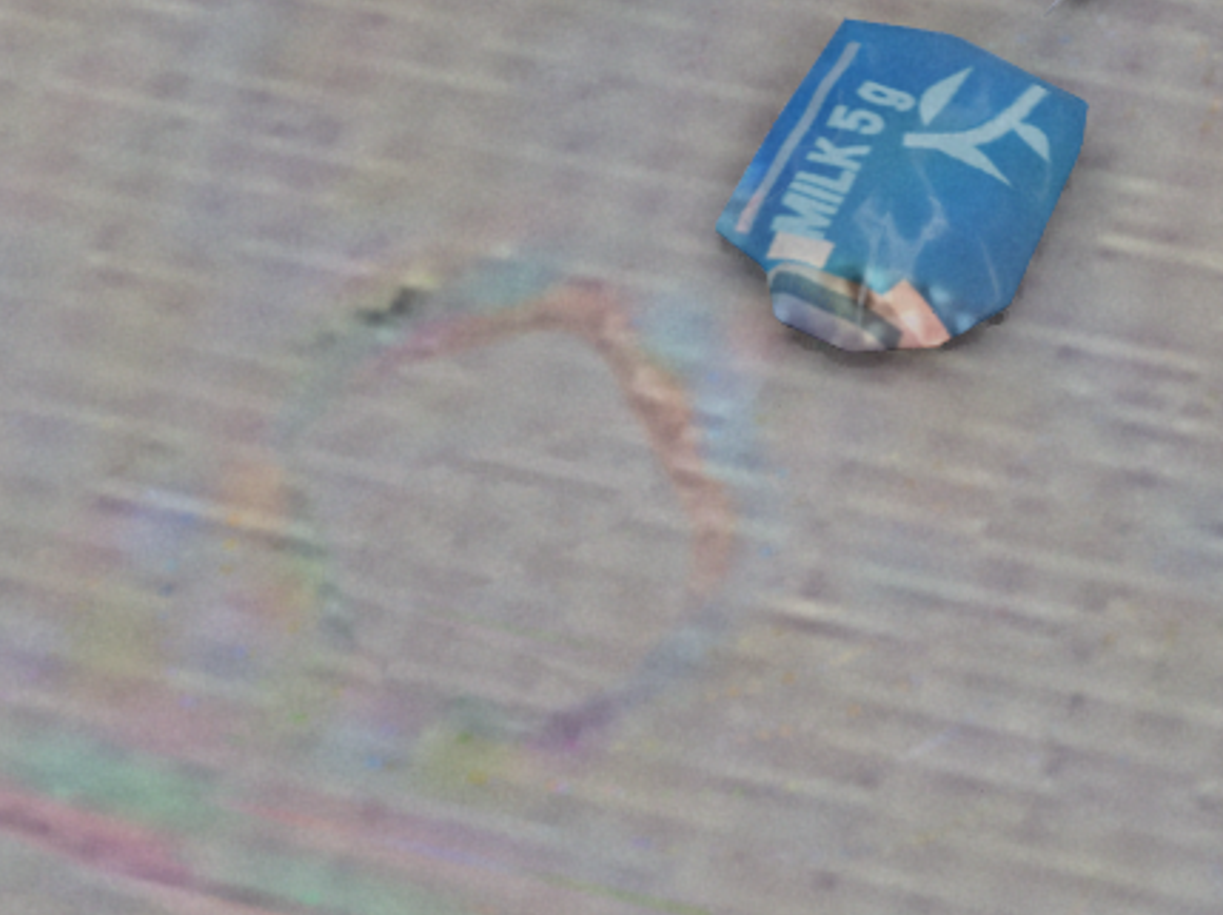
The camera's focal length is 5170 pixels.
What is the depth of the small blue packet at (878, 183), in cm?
71.3
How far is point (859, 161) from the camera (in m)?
0.693
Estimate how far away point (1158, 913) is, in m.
0.643
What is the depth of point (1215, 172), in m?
0.699
